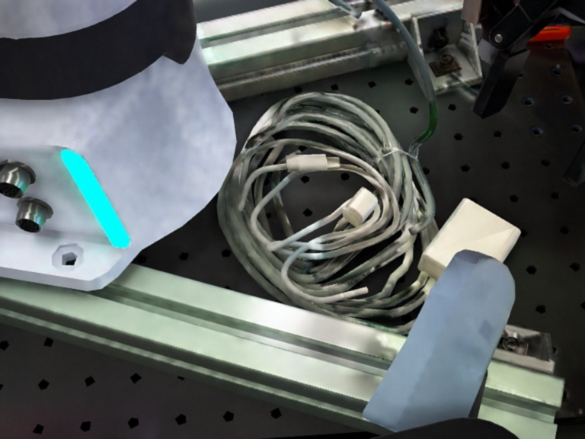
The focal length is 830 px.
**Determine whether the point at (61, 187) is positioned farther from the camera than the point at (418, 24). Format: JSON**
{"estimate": false}

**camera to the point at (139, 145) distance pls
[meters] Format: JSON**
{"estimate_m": 0.394}

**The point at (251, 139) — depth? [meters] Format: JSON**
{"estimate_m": 0.523}

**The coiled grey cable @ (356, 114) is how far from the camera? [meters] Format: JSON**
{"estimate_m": 0.528}

